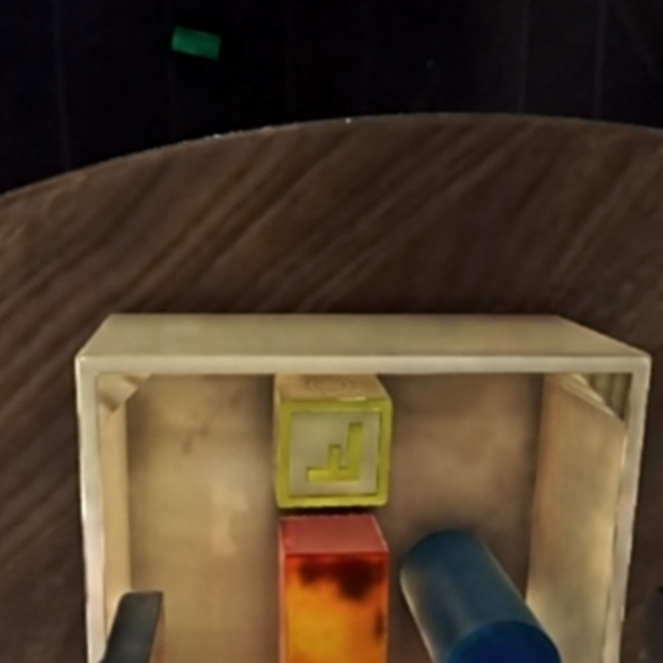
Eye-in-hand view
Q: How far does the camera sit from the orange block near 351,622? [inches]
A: Maybe 9.8 in.
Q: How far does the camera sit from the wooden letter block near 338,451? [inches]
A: Maybe 9.4 in.
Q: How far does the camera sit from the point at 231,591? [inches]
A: Maybe 10.8 in.
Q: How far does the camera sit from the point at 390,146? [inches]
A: Maybe 10.4 in.
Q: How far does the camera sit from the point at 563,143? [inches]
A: Maybe 10.6 in.
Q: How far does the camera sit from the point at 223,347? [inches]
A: Maybe 8.3 in.
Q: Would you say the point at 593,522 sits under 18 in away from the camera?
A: yep
